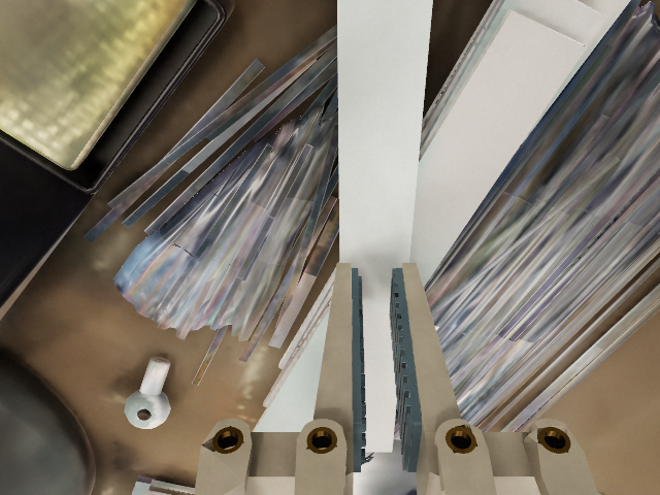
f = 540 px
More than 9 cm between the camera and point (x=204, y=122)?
Yes
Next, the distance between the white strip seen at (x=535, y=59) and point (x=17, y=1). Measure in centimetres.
12.0 cm
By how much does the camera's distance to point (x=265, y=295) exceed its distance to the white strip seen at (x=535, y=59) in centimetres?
6.0 cm
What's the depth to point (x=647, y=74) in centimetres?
13.9 cm
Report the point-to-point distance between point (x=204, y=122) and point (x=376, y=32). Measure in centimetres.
5.6 cm
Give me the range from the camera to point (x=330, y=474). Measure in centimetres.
10.1 cm
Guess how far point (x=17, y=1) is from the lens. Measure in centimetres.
12.4 cm
